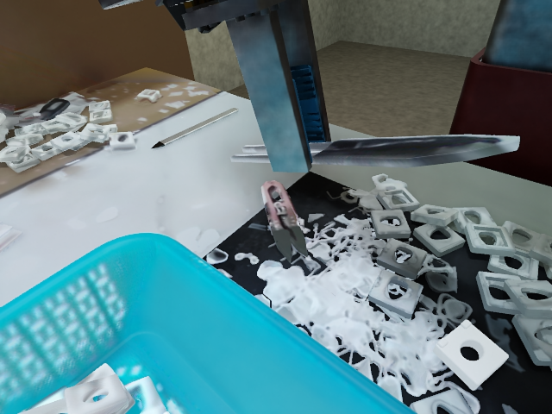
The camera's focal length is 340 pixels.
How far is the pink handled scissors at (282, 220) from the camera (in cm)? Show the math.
Physical span ≈ 2.7 cm
Opposite edges: (269, 225), (297, 215)
Apparent span = sqrt((297 - 269)^2 + (225 - 215)^2) = 30 px
Depth = focal length * physical span / apparent span = 340 * 2.7 / 30 = 30.6 cm
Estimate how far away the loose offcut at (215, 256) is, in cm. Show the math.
Physical span ≈ 1.8 cm
Opposite edges: (207, 256), (228, 256)
Apparent span = 228 - 207 = 21 px
Depth = focal length * physical span / apparent span = 340 * 1.8 / 21 = 29.1 cm
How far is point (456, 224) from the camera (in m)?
0.293
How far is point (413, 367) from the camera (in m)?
0.202
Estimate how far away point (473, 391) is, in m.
0.193
